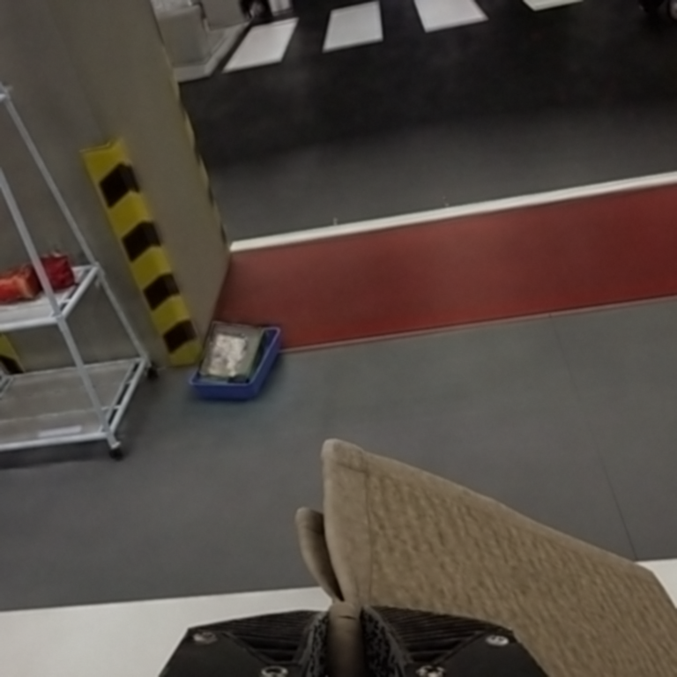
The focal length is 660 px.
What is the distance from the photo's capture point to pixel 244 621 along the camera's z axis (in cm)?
15.5

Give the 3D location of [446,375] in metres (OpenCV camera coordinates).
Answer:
(0.330, 0.114, 2.017)

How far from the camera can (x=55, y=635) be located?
59.9 centimetres

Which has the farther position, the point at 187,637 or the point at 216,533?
the point at 216,533

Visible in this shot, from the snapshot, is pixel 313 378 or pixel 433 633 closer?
pixel 433 633

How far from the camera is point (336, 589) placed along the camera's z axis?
21.5 centimetres

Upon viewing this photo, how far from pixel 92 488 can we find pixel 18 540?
230 mm

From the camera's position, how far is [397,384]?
202.9cm

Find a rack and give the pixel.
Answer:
(85, 383)

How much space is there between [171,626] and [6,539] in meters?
1.485

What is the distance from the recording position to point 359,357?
2180 millimetres

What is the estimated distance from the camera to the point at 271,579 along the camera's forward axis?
1547mm

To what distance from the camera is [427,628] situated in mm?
144

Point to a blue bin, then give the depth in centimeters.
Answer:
(226, 392), 211.4 centimeters

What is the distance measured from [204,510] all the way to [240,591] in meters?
0.292

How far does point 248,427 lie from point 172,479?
0.267 meters

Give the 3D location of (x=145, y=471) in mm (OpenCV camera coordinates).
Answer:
(-567, 389, 1936)

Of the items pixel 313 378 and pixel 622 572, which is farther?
pixel 313 378

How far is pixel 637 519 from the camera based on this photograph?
148.6 cm
